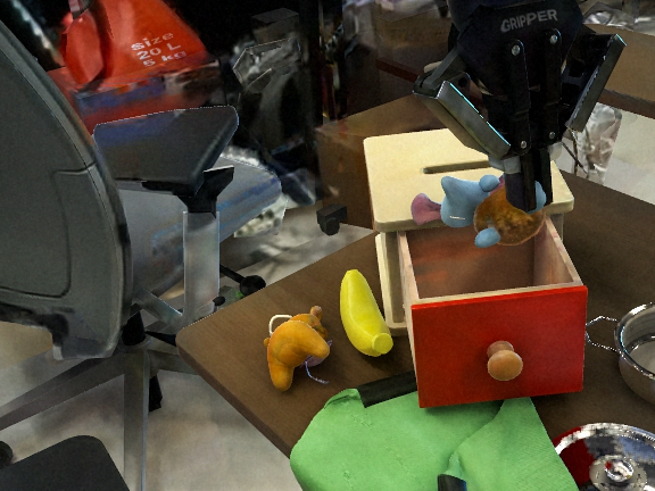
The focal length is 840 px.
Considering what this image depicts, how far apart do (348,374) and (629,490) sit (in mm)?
221

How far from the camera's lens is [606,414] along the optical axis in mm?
585

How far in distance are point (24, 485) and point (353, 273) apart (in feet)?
0.958

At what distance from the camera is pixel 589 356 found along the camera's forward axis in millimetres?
638

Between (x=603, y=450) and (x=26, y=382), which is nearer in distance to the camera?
(x=603, y=450)

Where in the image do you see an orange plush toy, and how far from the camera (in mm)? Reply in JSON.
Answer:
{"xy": [283, 357], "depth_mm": 631}

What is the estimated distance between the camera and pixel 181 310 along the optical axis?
5.615ft

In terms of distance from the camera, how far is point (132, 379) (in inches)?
59.58

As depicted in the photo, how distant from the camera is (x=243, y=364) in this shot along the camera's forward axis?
26.52 inches

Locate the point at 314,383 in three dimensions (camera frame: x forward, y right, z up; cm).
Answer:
(64.5, -1.0, -10.6)

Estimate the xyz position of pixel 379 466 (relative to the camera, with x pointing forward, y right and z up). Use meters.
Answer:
(0.563, 0.035, -0.148)

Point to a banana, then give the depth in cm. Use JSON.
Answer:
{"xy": [369, 340], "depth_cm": 63.8}

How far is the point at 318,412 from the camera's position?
60.8 cm

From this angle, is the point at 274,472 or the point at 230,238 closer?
the point at 274,472

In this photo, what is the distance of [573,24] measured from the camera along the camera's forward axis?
484 mm

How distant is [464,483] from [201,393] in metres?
1.228

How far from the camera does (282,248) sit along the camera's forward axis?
2.142 meters

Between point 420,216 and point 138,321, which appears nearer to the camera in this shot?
point 420,216

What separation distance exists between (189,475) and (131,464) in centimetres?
14.5
